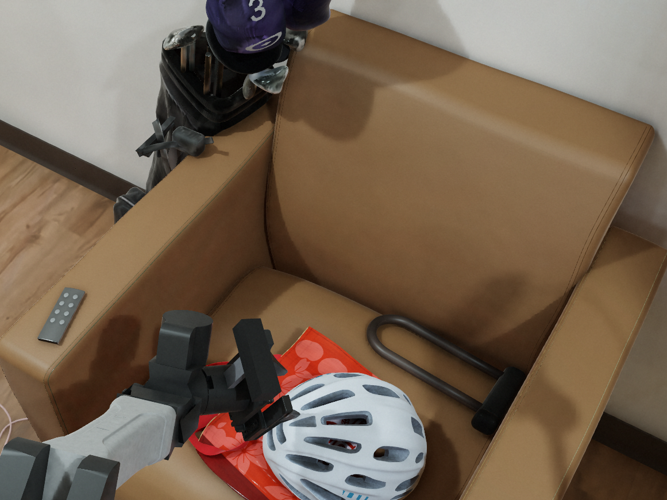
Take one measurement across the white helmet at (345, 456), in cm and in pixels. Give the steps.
Real size: about 22.4 cm
Endpoints: (285, 487), (420, 420)
Size in the image = sqrt((420 - 285)^2 + (487 - 420)^2) = 151 px
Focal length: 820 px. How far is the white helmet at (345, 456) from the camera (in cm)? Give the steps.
Distance = focal length * real size / size in the image = 820 * 22.4 / 151 = 121.6 cm
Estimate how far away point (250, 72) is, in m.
1.24
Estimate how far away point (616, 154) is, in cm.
116.3
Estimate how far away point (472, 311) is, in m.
1.35
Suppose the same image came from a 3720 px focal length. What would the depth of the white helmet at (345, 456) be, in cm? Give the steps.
Distance = focal length * real size / size in the image = 3720 * 22.4 / 151 = 551.8 cm
